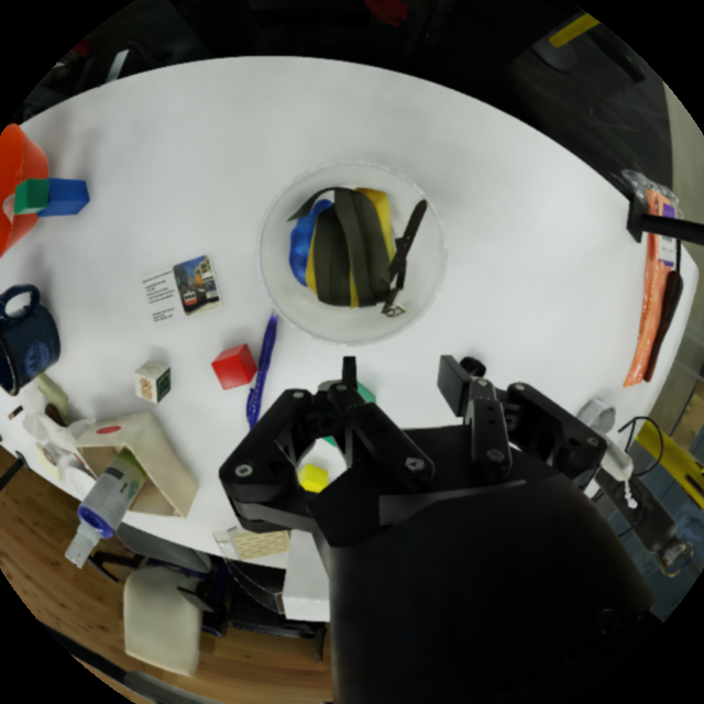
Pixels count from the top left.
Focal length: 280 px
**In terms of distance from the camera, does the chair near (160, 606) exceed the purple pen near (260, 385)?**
yep

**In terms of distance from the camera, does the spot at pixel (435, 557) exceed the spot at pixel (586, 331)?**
nope

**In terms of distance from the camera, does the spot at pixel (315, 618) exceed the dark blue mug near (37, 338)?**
yep

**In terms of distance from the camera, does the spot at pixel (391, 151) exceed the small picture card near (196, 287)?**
nope

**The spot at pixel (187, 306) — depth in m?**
0.239

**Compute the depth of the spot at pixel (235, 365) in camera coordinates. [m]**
0.234

